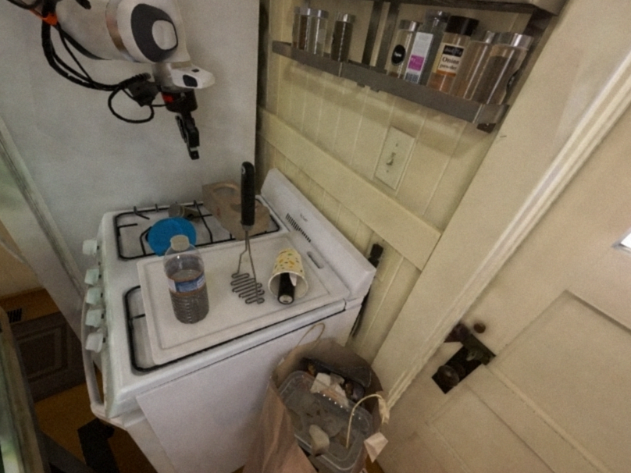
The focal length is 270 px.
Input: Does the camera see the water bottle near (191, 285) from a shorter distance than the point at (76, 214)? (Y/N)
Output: Y
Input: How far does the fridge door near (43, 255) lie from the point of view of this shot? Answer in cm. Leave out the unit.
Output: 86.7
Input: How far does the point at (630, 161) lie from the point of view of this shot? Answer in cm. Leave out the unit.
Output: 39.4
